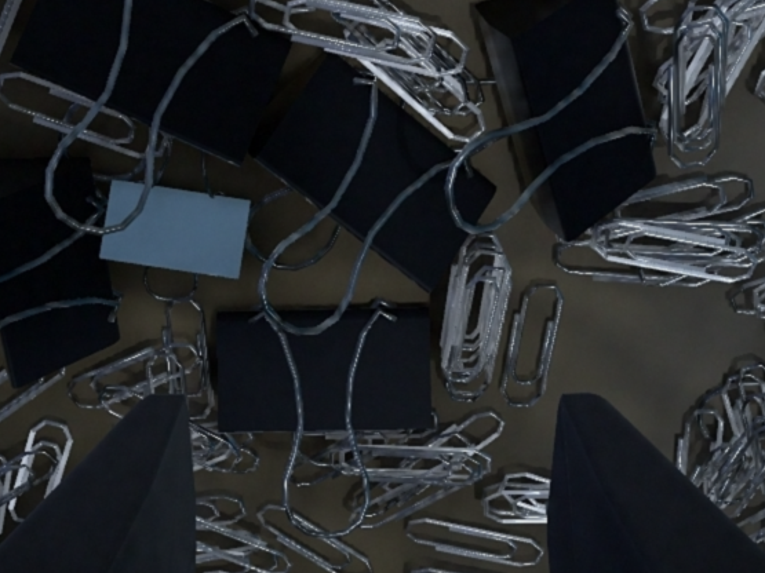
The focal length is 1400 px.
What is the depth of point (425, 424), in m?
0.208
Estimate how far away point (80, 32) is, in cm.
17.7
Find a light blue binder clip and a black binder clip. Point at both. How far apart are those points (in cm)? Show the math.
Light blue binder clip: at (184, 230), depth ≈ 19.9 cm
Black binder clip: at (126, 47), depth ≈ 17.8 cm
Gap across the image ≈ 2.4 cm
Depth gap = 19.9 − 17.8 = 2.1 cm
Distance = √(gap across the image² + depth gap²) = √(2.4² + 2.1²) = 3.2 cm
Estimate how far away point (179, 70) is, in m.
0.180
